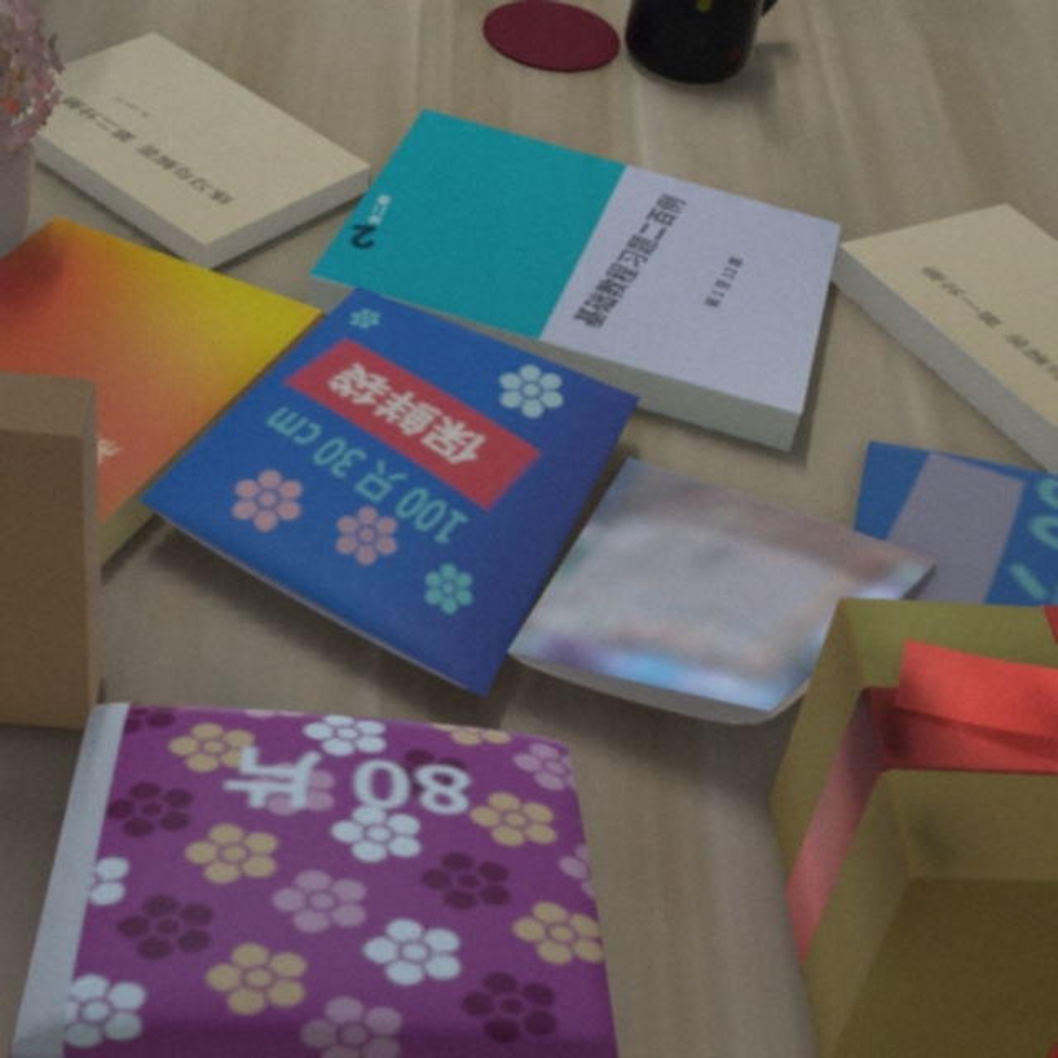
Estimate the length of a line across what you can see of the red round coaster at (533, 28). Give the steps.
True span ≈ 9.1 cm
Opposite edges: (482, 24), (619, 47)
Apparent span = sqrt((619 - 482)^2 + (47 - 24)^2) = 139 px
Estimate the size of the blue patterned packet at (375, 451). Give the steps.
True span ≈ 17.0 cm
Opposite edges: (253, 388), (561, 548)
Apparent span = sqrt((561 - 253)^2 + (548 - 388)^2) = 347 px
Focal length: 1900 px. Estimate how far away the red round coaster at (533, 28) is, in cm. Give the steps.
Depth = focal length * true span / apparent span = 1900 * 9.1 / 139 = 124.4 cm
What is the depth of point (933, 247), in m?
1.081
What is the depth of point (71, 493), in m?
0.684
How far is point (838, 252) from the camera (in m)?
1.072
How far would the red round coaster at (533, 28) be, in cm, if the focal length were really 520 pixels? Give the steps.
Depth = focal length * true span / apparent span = 520 * 9.1 / 139 = 34.0 cm
